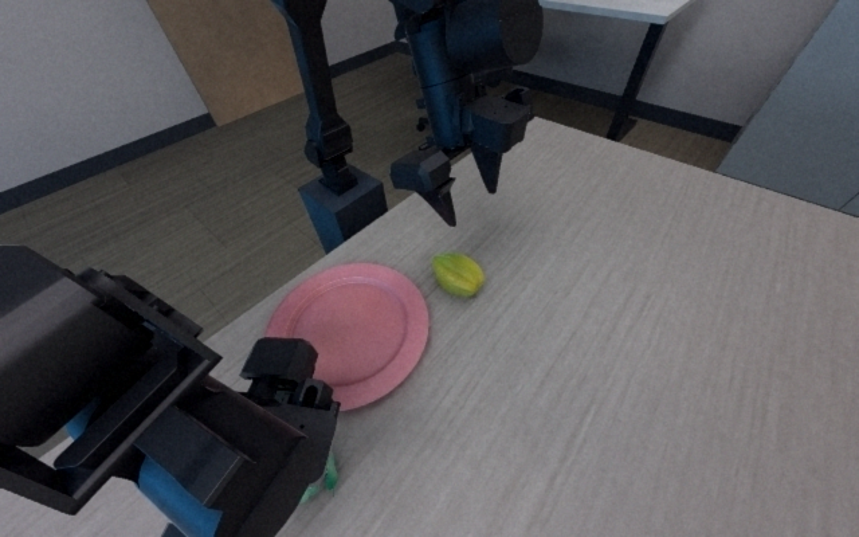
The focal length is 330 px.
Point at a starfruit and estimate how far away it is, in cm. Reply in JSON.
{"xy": [452, 270], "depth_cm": 51.4}
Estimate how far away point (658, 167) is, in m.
0.735
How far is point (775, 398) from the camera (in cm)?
41.3
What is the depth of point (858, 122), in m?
1.308
